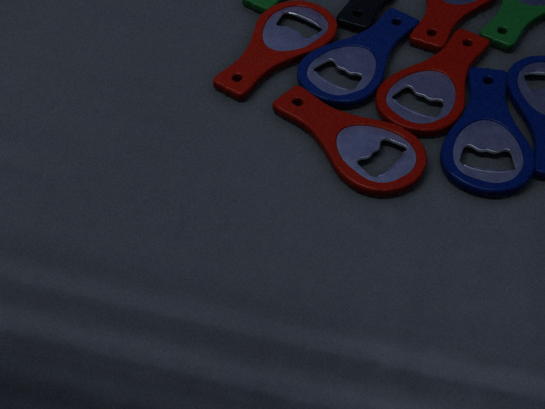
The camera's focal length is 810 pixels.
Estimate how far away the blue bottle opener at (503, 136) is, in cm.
43.1
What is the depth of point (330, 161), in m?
0.431
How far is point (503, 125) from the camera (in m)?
0.443
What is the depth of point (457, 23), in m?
0.501
